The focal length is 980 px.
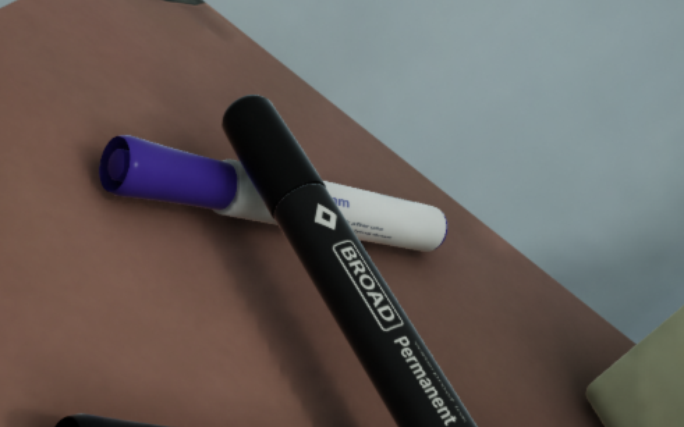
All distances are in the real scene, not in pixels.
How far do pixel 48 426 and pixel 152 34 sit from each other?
17.8 centimetres

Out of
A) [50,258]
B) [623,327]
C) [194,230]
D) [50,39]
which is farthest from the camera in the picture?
[623,327]

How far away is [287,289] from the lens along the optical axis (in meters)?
0.280

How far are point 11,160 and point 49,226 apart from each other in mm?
22

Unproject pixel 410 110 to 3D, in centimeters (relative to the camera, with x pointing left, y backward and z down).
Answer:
(-4.5, -64.6, -6.8)

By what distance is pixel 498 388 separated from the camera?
31.4 cm

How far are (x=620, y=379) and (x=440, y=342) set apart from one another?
0.220 ft

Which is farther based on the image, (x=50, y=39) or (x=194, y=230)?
(x=50, y=39)

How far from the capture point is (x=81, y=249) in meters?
0.237

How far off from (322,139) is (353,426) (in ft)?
0.448

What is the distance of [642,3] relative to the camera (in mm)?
593

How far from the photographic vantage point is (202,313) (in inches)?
9.78

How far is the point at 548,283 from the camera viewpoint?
39.9cm

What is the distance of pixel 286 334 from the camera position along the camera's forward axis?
0.264 m

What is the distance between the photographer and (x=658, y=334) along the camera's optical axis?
12.82 inches

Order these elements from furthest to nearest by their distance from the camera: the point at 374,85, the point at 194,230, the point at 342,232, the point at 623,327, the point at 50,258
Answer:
the point at 623,327 > the point at 374,85 > the point at 194,230 > the point at 342,232 > the point at 50,258

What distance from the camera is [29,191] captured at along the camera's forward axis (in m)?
0.240

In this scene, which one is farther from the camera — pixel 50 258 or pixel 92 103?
pixel 92 103

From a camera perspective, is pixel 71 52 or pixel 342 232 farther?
pixel 71 52

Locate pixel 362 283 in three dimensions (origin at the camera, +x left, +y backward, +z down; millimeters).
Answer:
(-5, -244, 17)

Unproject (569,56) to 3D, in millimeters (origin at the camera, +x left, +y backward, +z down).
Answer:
(-141, -614, -98)

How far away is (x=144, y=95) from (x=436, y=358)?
122mm

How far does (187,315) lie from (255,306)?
2.5cm
